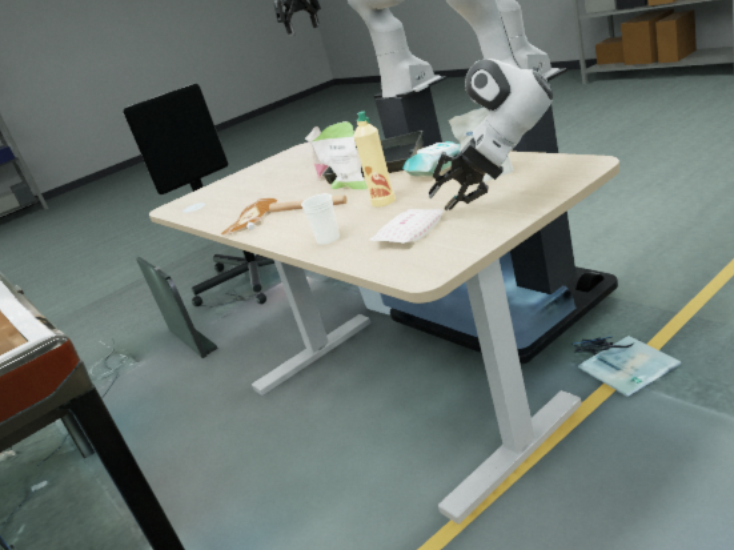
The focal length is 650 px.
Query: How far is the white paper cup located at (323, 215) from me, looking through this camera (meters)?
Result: Roughly 1.49 metres.
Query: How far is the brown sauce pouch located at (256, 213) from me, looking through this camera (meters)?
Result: Roughly 1.84 metres.
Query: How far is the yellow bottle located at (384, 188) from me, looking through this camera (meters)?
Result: Roughly 1.64 metres.
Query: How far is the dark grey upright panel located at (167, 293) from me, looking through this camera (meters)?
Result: Roughly 2.75 metres.
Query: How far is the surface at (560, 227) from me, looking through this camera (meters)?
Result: Roughly 2.01 metres.
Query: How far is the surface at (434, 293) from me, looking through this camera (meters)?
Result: Roughly 1.19 metres.
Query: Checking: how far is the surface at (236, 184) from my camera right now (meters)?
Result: Roughly 2.26 metres.
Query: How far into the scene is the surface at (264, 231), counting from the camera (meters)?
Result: Roughly 1.73 metres.
